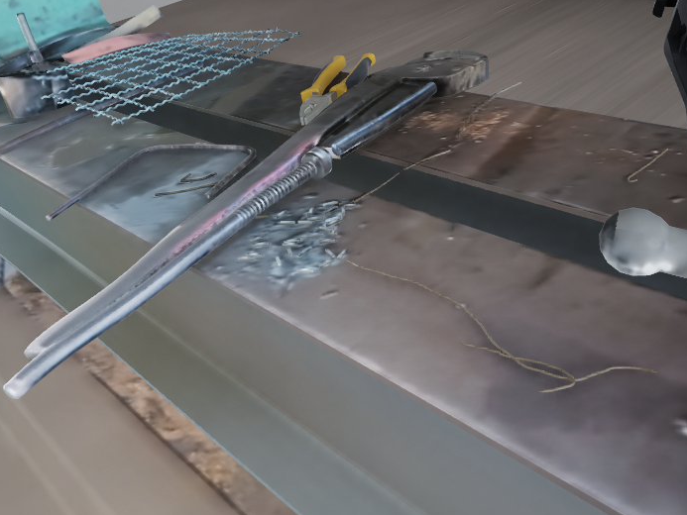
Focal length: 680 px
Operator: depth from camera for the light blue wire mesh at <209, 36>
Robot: 113.2 centimetres
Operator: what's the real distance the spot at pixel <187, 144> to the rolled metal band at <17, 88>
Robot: 33.3 centimetres
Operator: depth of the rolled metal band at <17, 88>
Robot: 89.7 centimetres
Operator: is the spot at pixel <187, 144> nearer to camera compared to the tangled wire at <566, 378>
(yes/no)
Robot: No
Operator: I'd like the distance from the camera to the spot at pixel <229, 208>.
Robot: 55.5 centimetres
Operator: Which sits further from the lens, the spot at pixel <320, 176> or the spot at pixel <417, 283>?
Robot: The spot at pixel <320, 176>
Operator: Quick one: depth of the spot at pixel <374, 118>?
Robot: 66.7 centimetres
